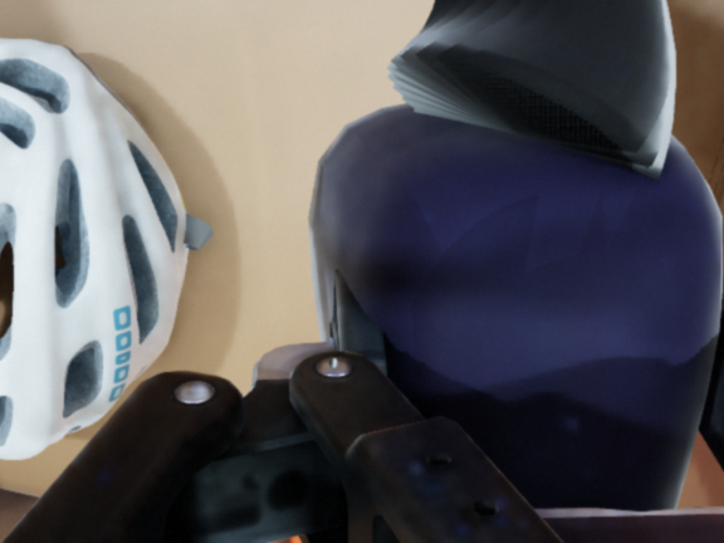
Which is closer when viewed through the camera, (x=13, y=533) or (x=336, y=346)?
(x=13, y=533)

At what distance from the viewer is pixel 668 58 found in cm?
13.9

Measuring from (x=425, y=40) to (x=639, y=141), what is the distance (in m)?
0.035

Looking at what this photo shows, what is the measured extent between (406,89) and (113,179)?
1.040 feet

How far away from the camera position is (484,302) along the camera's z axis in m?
0.128

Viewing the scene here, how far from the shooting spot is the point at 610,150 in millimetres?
130

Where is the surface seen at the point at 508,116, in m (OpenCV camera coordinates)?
(0.022, -0.023, 0.141)

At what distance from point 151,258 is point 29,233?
0.227 ft

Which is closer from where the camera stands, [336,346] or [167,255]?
[336,346]

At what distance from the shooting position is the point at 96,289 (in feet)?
1.464

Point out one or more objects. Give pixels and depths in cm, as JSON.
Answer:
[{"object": "white helmet", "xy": [121, 225], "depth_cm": 45.1}]

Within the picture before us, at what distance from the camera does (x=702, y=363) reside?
0.444 feet

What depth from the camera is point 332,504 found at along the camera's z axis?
0.124 meters

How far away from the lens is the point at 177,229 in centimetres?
49.5

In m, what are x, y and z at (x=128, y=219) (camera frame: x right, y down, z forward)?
(-0.116, -0.026, 0.461)

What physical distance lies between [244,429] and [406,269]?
0.109 ft

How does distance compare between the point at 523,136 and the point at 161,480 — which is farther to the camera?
the point at 523,136

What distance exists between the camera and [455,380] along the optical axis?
13.0 centimetres
